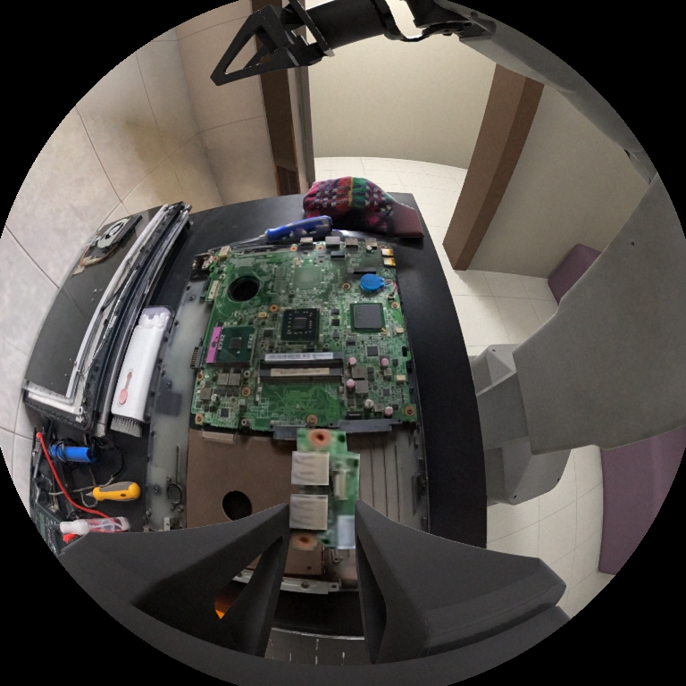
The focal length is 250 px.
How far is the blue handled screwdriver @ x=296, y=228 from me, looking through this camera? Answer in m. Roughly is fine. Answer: In camera coordinates, the blue handled screwdriver @ x=296, y=228 has a depth of 0.27 m.
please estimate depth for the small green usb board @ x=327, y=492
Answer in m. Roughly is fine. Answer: The picture puts the small green usb board @ x=327, y=492 at a depth of 0.08 m.
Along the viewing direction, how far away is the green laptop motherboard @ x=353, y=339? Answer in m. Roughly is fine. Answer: The range from the camera to the green laptop motherboard @ x=353, y=339 is 0.21 m.
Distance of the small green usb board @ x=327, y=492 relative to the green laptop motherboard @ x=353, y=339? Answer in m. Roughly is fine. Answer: A string stretched from the green laptop motherboard @ x=353, y=339 to the small green usb board @ x=327, y=492 would measure 0.14 m.
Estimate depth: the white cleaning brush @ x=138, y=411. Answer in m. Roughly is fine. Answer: In camera coordinates, the white cleaning brush @ x=138, y=411 has a depth of 0.17 m.
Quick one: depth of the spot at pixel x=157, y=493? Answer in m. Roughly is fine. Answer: The distance between the camera and the spot at pixel x=157, y=493 comes out to 0.15 m.
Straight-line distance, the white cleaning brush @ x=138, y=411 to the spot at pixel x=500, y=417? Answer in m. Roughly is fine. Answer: distance from the white cleaning brush @ x=138, y=411 to the spot at pixel x=500, y=417 is roughly 0.51 m
